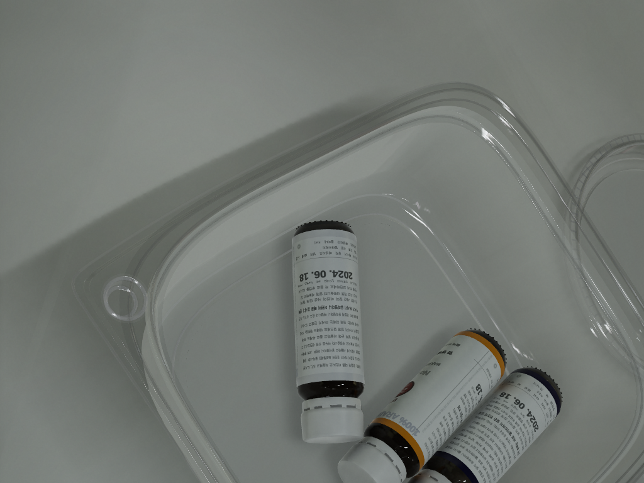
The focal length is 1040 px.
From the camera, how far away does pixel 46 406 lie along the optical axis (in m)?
0.336

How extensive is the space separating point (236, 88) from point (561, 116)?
16.4cm

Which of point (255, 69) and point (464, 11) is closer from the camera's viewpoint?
point (255, 69)

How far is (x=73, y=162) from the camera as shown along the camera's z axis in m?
0.365

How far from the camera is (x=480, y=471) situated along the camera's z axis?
37.4cm

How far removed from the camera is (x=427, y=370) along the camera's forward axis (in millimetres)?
387

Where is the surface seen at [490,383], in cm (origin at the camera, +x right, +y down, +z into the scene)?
(6.4, 5.4, 39.2)

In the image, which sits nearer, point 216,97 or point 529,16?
point 216,97

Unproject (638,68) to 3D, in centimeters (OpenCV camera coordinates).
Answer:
(15.7, -8.6, 51.7)

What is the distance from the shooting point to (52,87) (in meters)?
0.370

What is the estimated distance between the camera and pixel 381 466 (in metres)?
0.358

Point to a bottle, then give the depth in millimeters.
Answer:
[434, 386], 379 millimeters

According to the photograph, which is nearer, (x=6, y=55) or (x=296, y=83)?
(x=6, y=55)

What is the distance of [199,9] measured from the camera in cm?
40.8

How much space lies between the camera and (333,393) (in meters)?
0.360

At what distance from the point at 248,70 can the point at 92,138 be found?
72 mm

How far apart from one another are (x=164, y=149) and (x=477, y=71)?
158 mm

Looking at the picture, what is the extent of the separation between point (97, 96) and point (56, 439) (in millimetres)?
124
